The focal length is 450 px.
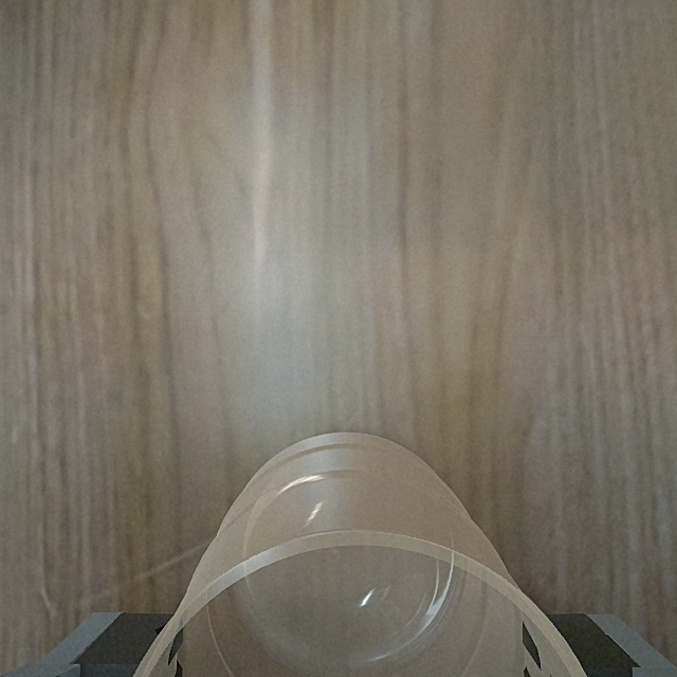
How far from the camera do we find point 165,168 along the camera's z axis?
0.154m

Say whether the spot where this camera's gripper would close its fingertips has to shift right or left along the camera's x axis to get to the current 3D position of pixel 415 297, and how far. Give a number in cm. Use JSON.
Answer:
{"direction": "right", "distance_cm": 2.3}

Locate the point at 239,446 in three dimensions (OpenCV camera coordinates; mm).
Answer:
(-32, 36, 149)

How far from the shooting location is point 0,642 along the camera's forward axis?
14.7 centimetres

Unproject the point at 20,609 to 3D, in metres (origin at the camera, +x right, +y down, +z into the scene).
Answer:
(-0.104, 0.088, 0.147)

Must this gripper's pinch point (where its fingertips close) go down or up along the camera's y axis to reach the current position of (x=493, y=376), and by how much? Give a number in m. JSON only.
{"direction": "up", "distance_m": 0.043}

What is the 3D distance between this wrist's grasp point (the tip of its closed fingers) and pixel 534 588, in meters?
0.091

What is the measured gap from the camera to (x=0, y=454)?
0.493 feet

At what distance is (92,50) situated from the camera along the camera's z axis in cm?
15.7

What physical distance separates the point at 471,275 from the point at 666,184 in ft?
0.235

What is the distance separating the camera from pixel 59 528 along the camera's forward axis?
0.487 ft

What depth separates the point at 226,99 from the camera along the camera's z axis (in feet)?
0.509

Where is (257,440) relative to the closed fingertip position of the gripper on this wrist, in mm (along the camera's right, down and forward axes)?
(-29, -22, 68)

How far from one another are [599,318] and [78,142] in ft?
0.608

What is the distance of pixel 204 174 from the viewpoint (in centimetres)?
15.4

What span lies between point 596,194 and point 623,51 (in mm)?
50

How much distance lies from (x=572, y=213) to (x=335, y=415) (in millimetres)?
103

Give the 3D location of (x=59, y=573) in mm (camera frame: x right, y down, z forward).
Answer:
(-91, 77, 148)

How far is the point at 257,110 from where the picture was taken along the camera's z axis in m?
0.155

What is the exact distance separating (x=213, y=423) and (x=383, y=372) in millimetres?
59

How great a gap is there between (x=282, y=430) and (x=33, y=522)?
0.088m

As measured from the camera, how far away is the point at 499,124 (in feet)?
0.500
